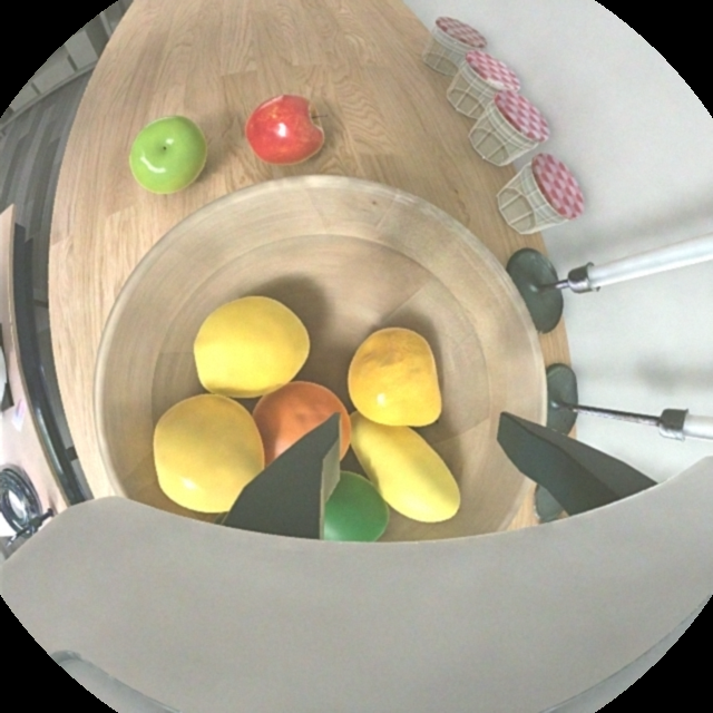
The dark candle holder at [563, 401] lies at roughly thirty-three centimetres from the camera.
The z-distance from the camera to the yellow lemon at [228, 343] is sixteen centimetres.
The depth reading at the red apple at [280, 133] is twenty centimetres.
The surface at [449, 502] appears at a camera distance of nineteen centimetres.
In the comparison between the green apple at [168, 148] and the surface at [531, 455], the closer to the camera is the surface at [531, 455].
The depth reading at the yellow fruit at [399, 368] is nineteen centimetres.
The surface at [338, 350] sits twenty-five centimetres from the camera.
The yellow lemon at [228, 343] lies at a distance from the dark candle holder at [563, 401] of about forty centimetres.
